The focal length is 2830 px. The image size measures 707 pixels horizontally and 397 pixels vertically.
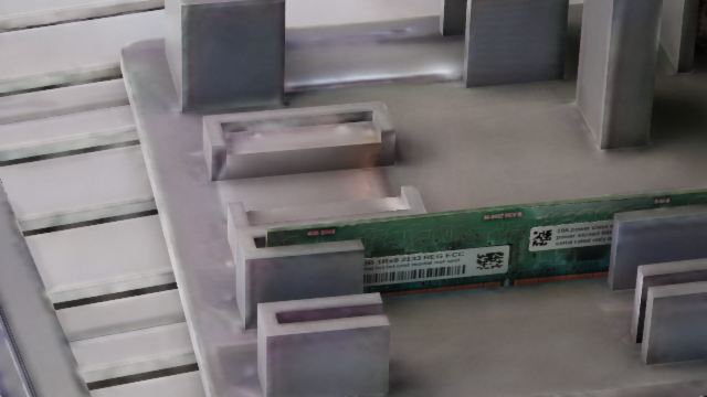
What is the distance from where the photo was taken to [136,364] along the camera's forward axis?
2.692ft

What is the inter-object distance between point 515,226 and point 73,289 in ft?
0.440

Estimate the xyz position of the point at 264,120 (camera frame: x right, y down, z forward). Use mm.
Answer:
(-28, -24, 889)

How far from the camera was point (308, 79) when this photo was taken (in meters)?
0.934

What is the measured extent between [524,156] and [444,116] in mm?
33

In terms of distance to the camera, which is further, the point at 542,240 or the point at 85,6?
the point at 85,6

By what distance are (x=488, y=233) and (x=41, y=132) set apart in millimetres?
170

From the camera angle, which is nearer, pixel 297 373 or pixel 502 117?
pixel 297 373

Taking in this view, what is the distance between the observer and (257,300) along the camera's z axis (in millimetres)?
816

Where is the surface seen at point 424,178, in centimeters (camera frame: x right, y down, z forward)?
(2.2, -0.6, 88.8)

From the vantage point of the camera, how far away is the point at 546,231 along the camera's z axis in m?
0.830

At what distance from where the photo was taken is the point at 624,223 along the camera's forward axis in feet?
2.717

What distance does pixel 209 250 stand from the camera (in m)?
0.852

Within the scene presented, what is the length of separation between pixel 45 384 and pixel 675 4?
261 millimetres

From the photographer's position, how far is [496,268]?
83.5 centimetres

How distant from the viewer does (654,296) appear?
31.47 inches

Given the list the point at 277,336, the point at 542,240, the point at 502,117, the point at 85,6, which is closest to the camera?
the point at 277,336

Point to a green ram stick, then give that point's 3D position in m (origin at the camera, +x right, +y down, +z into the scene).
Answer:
(523, 238), at (0.050, 0.012, 0.832)
